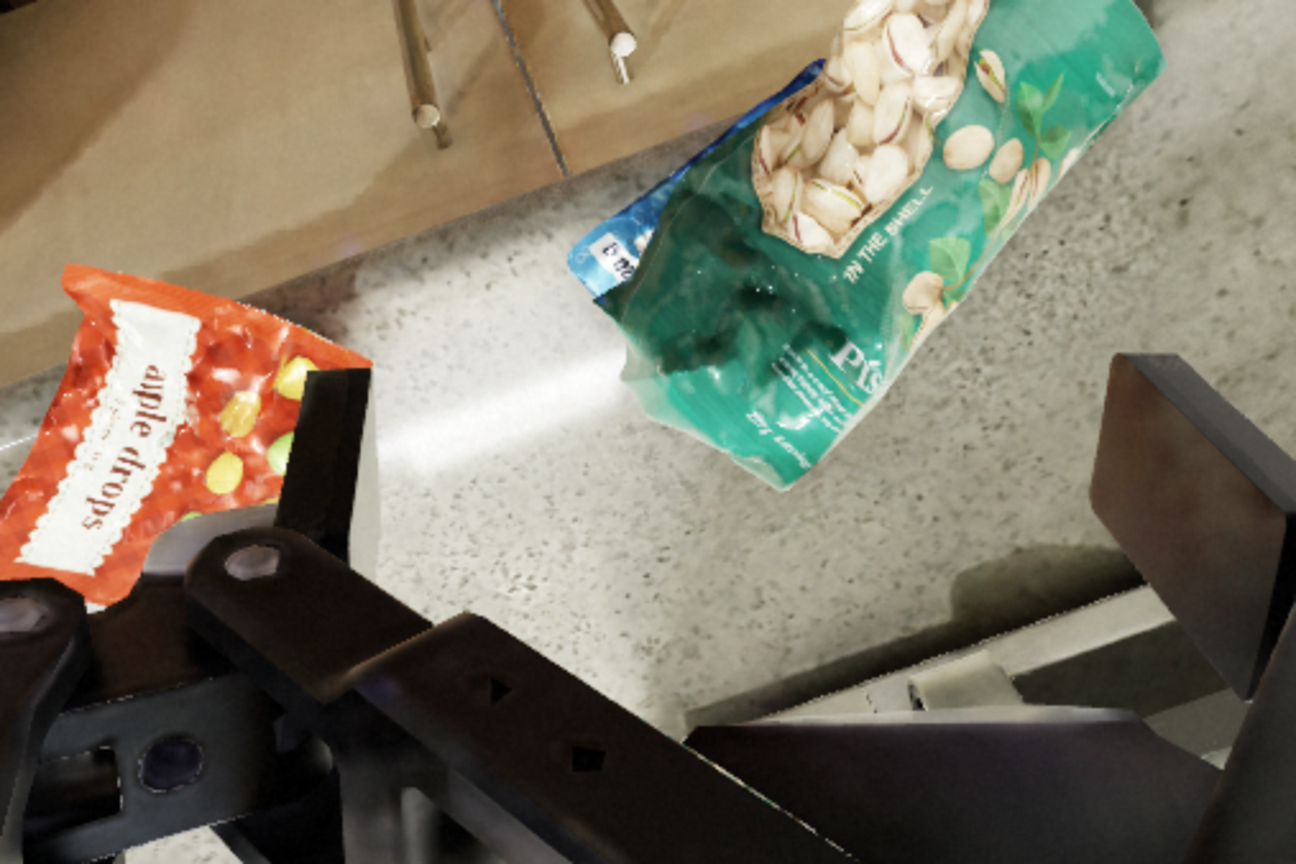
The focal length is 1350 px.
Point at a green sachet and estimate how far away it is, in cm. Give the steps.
Pixel: (796, 348)
Edges: (787, 99), (979, 275)
Span in pixels = sqrt((979 - 787)^2 + (275 - 99)^2) = 260 px
Physical span ≈ 8.2 cm
Distance = focal length * physical span / span in pixels = 1350 * 8.2 / 260 = 42.6 cm
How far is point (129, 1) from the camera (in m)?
1.03
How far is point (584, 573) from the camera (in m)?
0.53
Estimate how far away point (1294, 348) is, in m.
0.53
